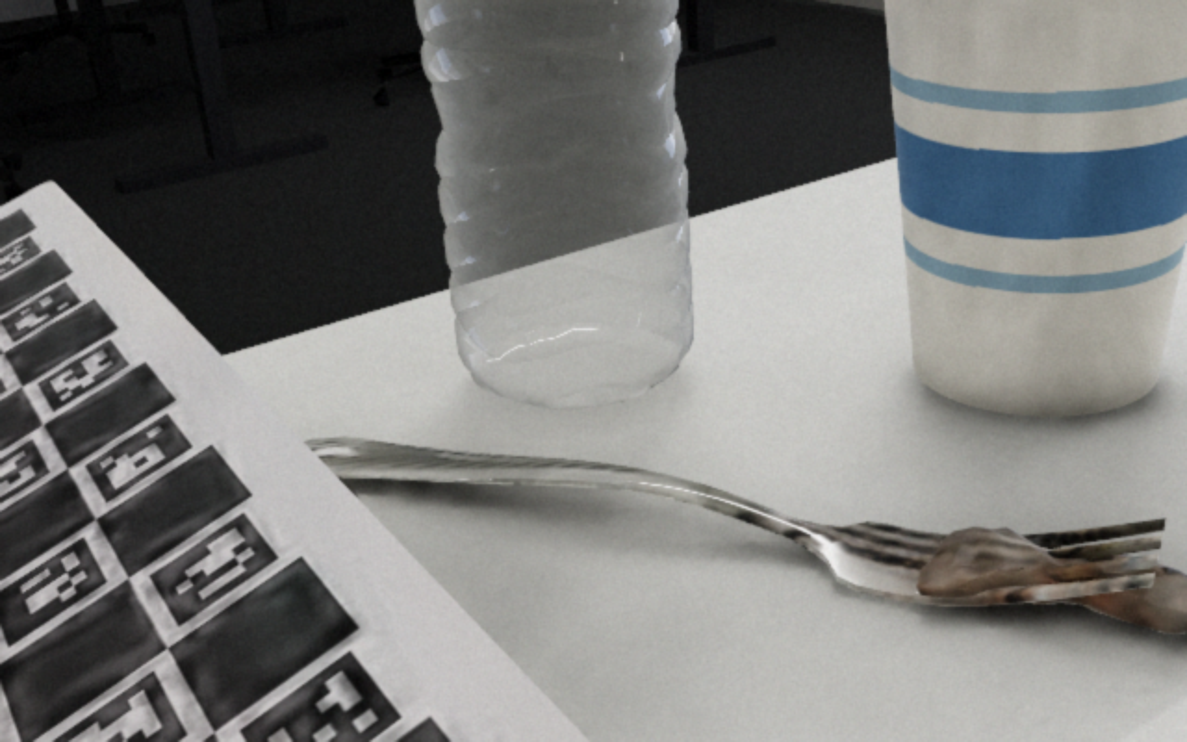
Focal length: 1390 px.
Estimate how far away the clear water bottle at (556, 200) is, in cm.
35.3
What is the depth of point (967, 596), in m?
0.270
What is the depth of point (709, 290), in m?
0.439
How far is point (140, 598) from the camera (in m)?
0.185
